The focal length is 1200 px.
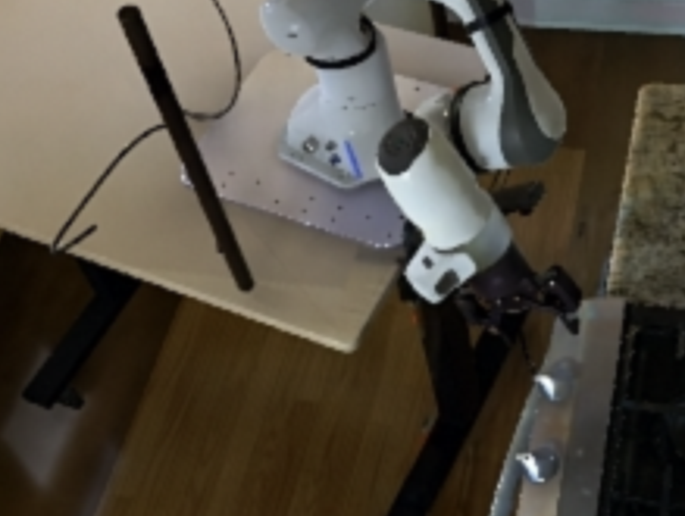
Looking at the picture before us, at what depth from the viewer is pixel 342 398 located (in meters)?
2.69

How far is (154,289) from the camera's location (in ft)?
9.75

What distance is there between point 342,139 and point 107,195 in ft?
1.38

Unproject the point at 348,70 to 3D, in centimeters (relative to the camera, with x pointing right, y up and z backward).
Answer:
(1.0, 26.7, -171.5)

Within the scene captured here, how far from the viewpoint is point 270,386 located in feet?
8.99

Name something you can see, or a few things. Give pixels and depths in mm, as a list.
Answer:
- stove grate (608, 495): 1439 mm

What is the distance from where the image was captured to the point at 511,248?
137.1cm

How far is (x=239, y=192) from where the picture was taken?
1.92m

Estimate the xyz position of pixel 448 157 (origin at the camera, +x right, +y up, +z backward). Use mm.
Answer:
(115, 107, -1284)

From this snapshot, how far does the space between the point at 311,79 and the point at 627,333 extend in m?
0.74

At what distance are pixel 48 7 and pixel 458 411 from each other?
1117 millimetres

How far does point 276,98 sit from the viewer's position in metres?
2.03

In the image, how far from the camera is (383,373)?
106.52 inches

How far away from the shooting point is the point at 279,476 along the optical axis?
8.518 feet
